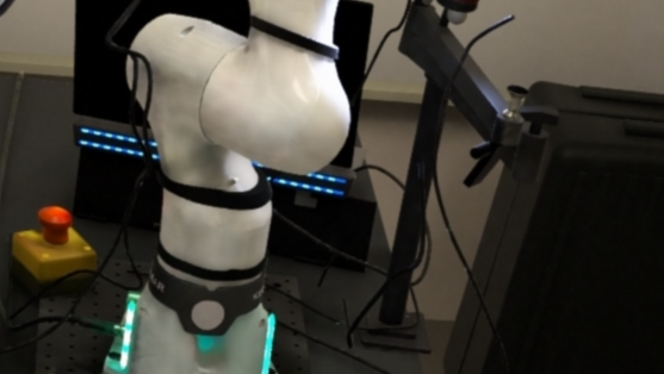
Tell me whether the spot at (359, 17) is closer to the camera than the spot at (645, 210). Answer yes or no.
Yes
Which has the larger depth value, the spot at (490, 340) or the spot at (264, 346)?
spot at (490, 340)
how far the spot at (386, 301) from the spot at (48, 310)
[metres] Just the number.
0.39
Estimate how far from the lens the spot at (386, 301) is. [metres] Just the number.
2.60
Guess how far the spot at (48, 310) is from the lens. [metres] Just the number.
2.52
